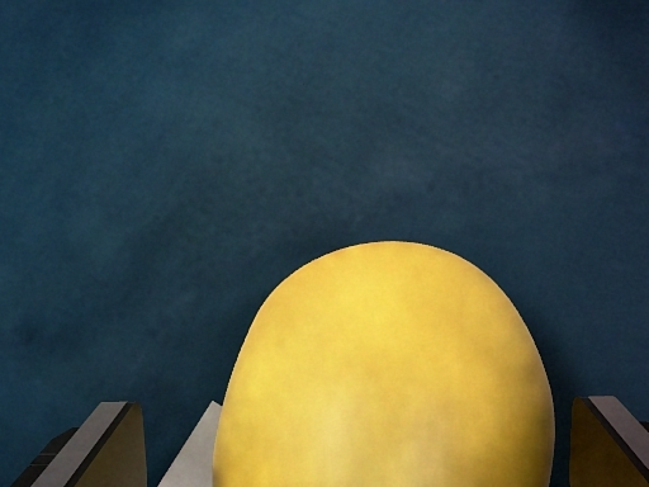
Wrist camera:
Input: Starting from the current fingertip position, how should the arm move in the gripper frame to reach point (171, 282)? Answer in a sentence.
Output: The move that takes the tool tip to point (171, 282), in its own frame, is 5.2 cm to the left, 1.6 cm up and 6.2 cm forward.
Input: Robot, how far forward along the approach axis is point (550, 25) from your fingertips? Answer in a sentence.
Output: Along where the gripper points, the separation between its tips and point (550, 25) is 9.7 cm.
Input: In a straight line, how far is point (280, 256) from the fingertips? Answer in a sentence.
Output: The distance separating point (280, 256) from the fingertips is 7.2 cm.
Input: Tell me which way, left or right, the TCP should go for point (550, 25). Answer in a sentence.
Output: Relative to the end effector, point (550, 25) falls on the right.
Input: How far above or below the gripper's pointing line does point (550, 25) sit in the in-hand camera? Answer in a sentence.
Output: Measured in the wrist cam image, point (550, 25)'s vertical distance from the end effector's aim line is 9.0 cm up.
